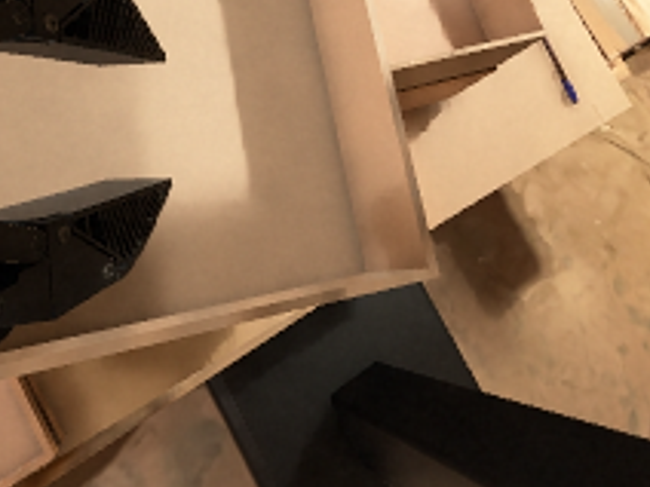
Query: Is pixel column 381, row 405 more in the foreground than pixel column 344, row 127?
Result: nope
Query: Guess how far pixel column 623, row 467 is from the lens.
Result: Somewhere near 623 millimeters.
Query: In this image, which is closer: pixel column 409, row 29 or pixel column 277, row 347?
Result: Pixel column 409, row 29.
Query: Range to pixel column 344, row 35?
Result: Roughly 310 millimeters from the viewpoint.
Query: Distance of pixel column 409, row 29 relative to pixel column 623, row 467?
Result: About 528 millimeters, straight-line.
